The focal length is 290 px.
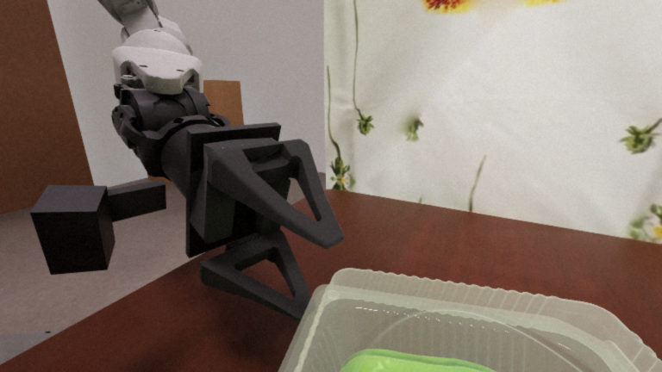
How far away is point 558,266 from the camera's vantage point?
0.343 m

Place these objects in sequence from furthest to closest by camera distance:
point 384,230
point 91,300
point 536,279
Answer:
point 91,300 → point 384,230 → point 536,279

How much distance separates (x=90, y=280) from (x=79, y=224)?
1.840m

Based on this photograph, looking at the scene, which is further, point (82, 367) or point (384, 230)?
point (384, 230)

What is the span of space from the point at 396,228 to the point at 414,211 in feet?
0.265

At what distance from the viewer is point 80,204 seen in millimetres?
143

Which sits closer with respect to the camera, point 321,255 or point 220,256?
point 220,256

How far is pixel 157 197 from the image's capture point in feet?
0.623

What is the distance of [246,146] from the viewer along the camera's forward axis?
0.557 ft

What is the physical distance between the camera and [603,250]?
0.379 m

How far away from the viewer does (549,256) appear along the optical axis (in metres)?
0.364

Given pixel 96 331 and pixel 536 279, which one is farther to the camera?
pixel 536 279

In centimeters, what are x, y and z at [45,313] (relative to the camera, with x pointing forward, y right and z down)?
(128.9, -126.0, 56.5)

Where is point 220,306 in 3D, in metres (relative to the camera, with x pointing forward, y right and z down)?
(0.277, -0.105, 0.114)

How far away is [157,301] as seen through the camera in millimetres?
283

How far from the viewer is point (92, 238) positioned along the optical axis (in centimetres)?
15.0

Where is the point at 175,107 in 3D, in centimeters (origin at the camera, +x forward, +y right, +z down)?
(26.1, -13.9, -7.0)

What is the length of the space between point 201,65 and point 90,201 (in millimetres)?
247

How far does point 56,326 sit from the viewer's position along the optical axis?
3.996ft

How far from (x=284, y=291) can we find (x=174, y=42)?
1.271 ft

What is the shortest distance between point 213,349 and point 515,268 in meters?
0.328

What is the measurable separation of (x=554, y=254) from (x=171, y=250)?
1948 mm

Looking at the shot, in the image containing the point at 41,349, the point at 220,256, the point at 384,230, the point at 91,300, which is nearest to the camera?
the point at 220,256
